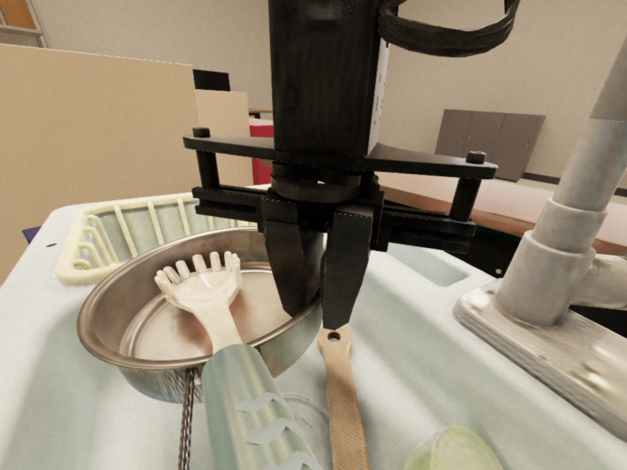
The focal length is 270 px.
which nearer the spot at pixel <480, 365> vs the yellow basket at <66, 255>: spot at pixel <480, 365>
which nearer the spot at pixel <303, 409> vs the spot at pixel <85, 216>: spot at pixel <303, 409>
which nearer the spot at pixel <621, 465> vs the spot at pixel <150, 233>: spot at pixel <621, 465>
which nearer the spot at pixel <202, 231> vs the spot at pixel <384, 464>: spot at pixel <384, 464>
dist the spot at pixel <85, 216> to the yellow basket at <66, 255> (inches): 2.9
